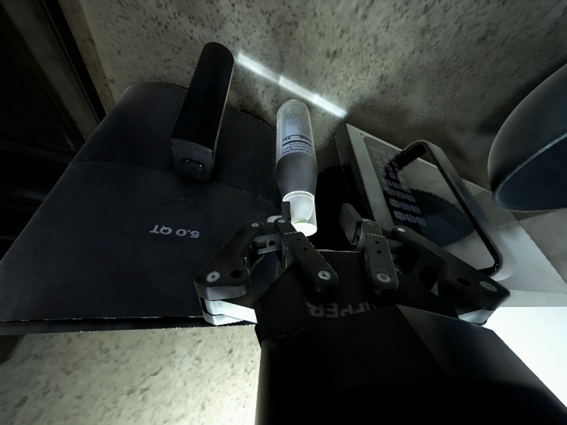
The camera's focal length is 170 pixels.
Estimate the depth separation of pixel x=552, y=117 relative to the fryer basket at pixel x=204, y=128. 4.1 centimeters
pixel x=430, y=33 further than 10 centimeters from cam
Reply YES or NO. YES
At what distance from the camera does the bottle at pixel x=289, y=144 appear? 20.9 centimeters
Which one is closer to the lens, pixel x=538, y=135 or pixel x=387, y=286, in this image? pixel x=387, y=286
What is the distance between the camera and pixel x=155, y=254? 14.0 centimeters
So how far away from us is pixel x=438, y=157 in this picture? 23.0 centimeters
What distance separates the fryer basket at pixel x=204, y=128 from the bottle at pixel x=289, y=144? 9.7 centimeters
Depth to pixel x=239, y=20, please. 19.1 centimeters
